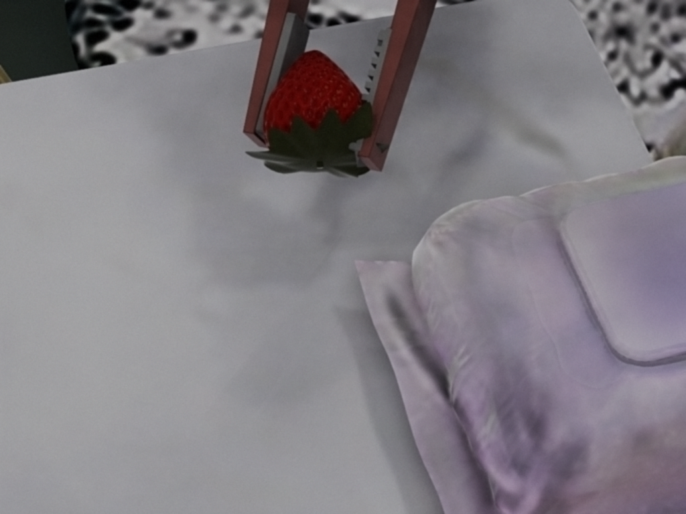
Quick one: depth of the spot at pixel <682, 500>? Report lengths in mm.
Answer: 509 millimetres
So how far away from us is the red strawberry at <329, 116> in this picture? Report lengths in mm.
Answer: 530 millimetres
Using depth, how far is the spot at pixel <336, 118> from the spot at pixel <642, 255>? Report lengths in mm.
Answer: 102 millimetres
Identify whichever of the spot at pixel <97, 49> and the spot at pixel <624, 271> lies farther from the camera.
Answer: the spot at pixel <97, 49>
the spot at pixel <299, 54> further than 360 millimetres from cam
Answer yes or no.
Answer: yes
